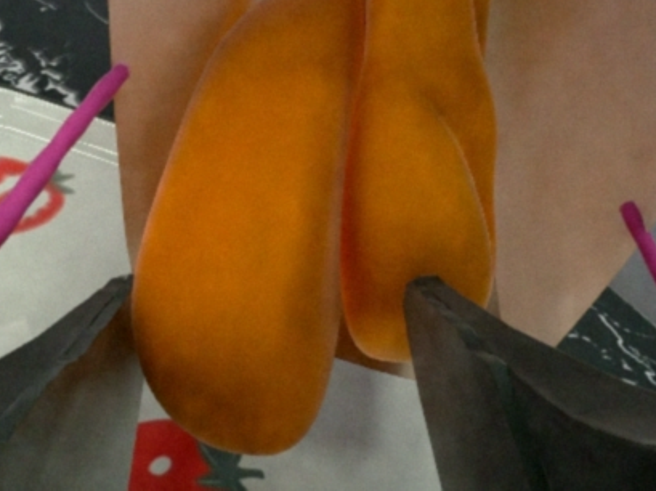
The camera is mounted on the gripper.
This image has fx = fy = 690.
To be in line with the surface at (514, 127), the fingertips should slide 3.6 inches to the right.
The lateral offset of the surface at (384, 127) from the gripper fingertips is 1.0 inches to the right.
With respect to the gripper tips, the lateral displacement of the surface at (323, 77) is 0.5 inches to the right.
